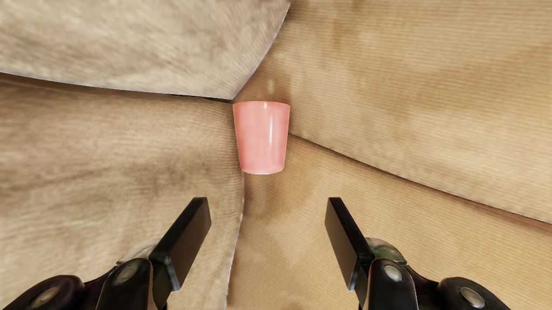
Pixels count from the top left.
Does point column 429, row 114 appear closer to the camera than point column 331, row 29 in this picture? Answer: Yes.
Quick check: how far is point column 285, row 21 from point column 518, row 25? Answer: Approx. 0.194 m.
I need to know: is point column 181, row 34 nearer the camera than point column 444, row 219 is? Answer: Yes.
